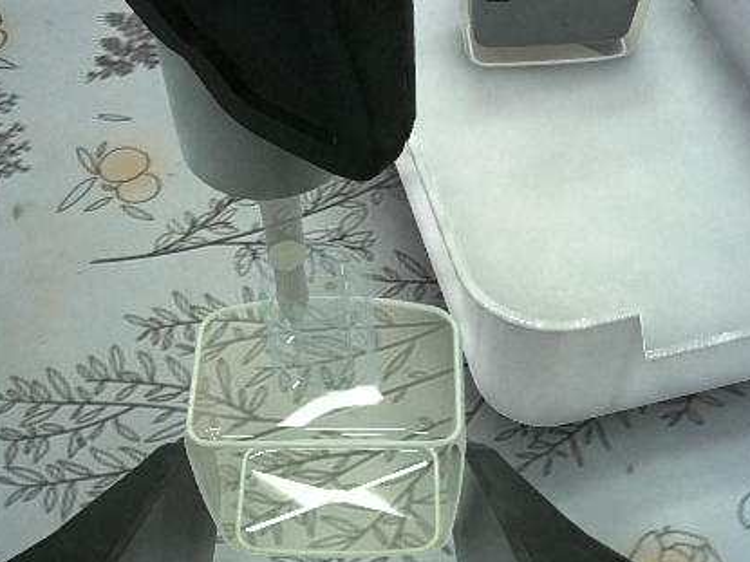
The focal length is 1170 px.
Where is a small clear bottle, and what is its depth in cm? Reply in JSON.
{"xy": [308, 458], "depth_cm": 12.5}
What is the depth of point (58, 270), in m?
0.225
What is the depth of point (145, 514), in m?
0.114
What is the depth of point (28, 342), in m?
0.215
